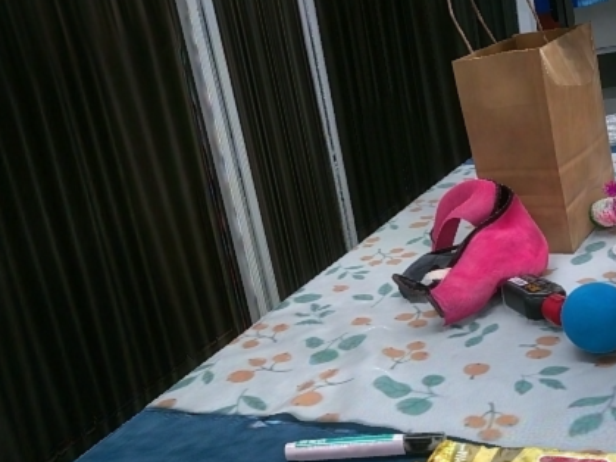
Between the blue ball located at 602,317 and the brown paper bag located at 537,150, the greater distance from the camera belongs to the brown paper bag.
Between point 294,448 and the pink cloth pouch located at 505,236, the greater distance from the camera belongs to the pink cloth pouch located at 505,236.
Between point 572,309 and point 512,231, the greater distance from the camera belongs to point 512,231.
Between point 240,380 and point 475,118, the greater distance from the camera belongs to point 475,118.
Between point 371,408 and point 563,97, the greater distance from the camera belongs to point 563,97.
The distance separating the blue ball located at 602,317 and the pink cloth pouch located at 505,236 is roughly 228 mm.
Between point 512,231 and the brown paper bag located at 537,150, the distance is 111 mm.
